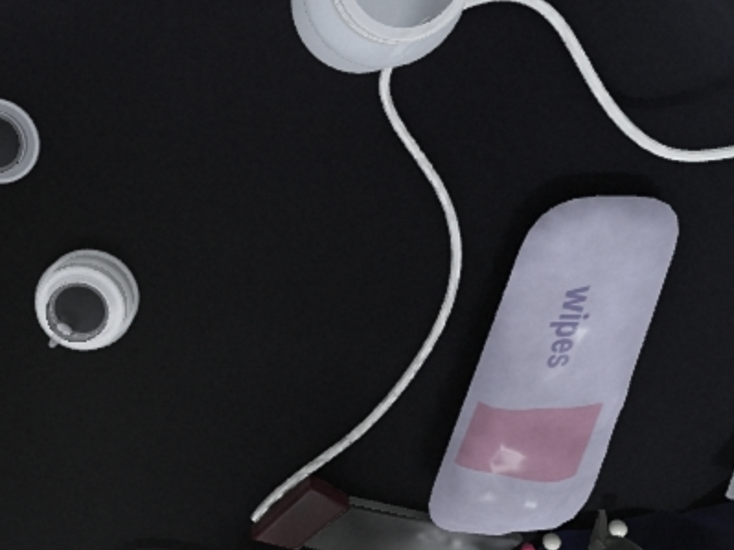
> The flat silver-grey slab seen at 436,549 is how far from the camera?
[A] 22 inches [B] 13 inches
[B] 13 inches
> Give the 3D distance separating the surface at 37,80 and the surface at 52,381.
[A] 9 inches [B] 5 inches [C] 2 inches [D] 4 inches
[B] 5 inches
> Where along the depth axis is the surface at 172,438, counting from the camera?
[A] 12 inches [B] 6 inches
[A] 12 inches
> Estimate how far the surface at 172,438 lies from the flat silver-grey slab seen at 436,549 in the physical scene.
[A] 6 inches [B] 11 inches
[A] 6 inches
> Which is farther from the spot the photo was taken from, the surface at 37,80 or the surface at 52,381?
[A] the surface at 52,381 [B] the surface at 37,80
[A] the surface at 52,381
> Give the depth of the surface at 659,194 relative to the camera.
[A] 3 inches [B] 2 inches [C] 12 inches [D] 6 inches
[C] 12 inches
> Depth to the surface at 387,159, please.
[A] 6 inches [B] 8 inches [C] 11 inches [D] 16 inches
[C] 11 inches
